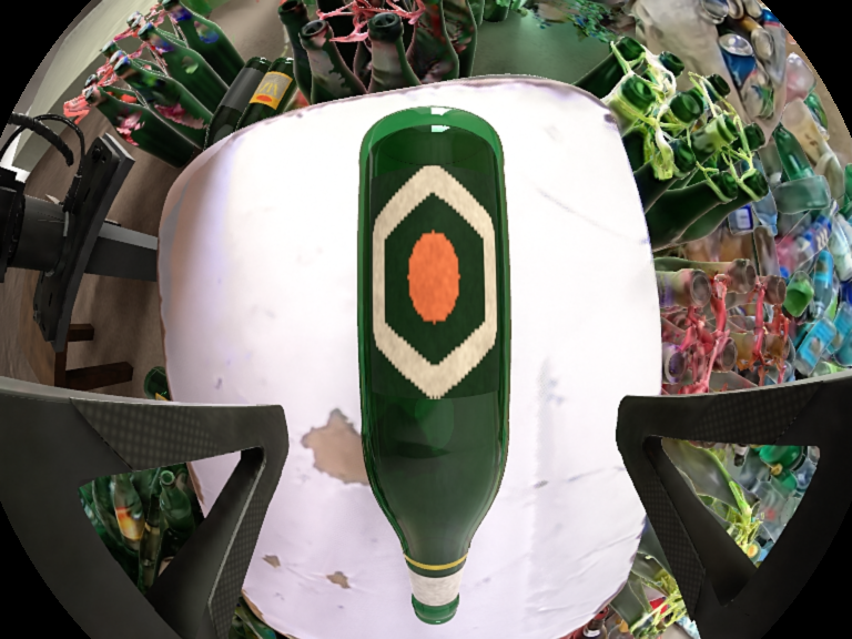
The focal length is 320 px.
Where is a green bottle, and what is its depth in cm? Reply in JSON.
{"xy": [458, 322], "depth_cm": 10.5}
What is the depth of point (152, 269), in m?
0.28
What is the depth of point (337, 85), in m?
0.25
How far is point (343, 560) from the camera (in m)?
0.17
